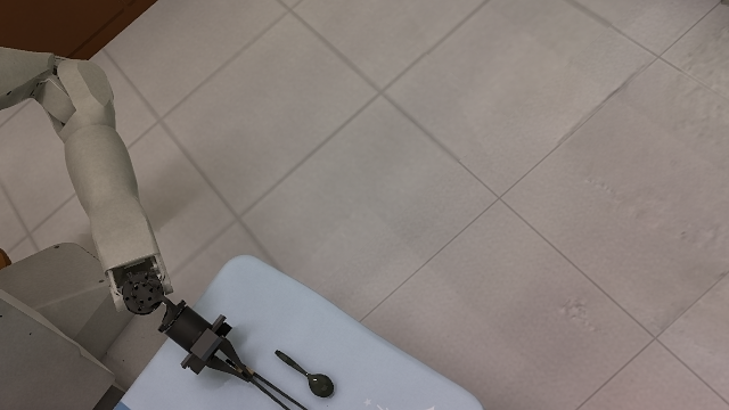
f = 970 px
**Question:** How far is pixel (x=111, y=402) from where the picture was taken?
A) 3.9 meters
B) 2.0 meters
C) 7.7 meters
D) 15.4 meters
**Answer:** B

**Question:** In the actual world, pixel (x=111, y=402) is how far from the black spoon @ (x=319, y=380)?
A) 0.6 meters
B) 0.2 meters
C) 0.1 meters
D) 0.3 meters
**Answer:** A

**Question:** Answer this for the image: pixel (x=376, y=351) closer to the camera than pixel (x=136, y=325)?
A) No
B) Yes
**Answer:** B

